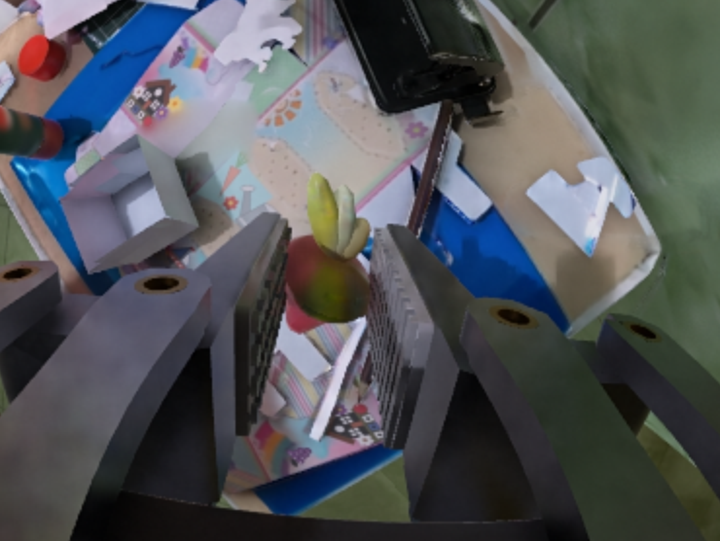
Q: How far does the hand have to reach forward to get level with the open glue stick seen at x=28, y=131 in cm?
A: Around 14.1 cm.
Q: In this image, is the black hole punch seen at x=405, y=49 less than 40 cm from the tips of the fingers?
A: Yes.
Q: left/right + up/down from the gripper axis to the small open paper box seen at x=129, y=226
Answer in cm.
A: 12.4 cm to the left, then 2.3 cm down.
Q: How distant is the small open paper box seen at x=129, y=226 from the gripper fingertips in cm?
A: Around 19.5 cm.
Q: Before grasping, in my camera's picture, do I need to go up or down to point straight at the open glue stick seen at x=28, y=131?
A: Up.
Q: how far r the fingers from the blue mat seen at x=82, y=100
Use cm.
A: Around 26.0 cm.
